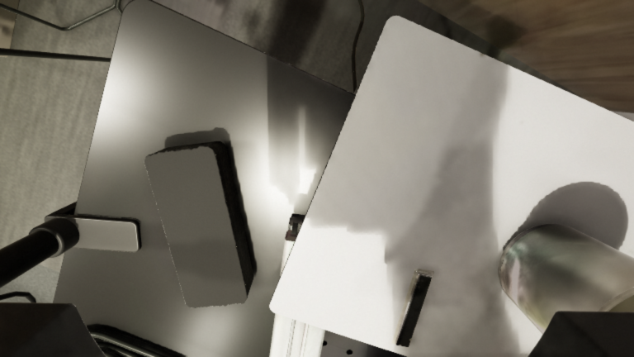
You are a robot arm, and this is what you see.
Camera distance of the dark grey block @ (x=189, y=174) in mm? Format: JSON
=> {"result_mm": 221}
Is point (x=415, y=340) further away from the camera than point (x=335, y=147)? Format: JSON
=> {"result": true}
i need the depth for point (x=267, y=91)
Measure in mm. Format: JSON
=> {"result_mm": 233}
